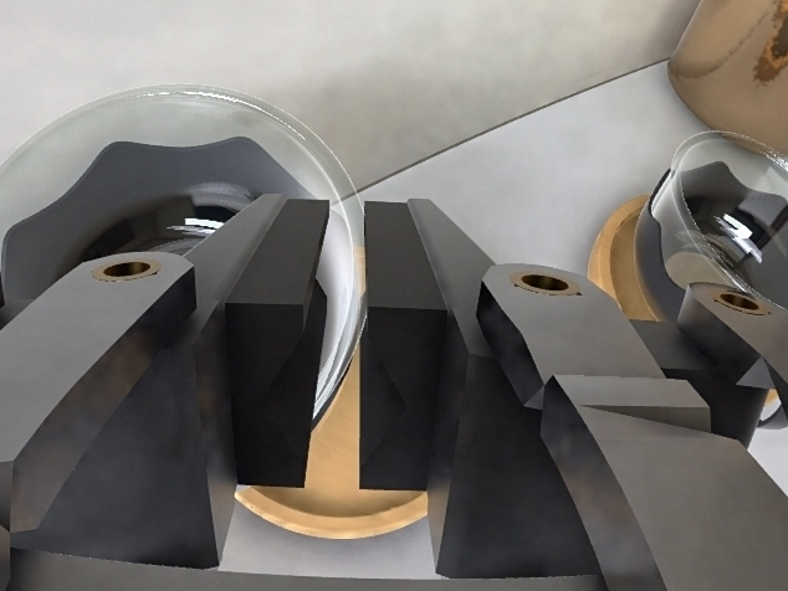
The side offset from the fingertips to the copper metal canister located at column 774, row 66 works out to 19 centimeters to the right.
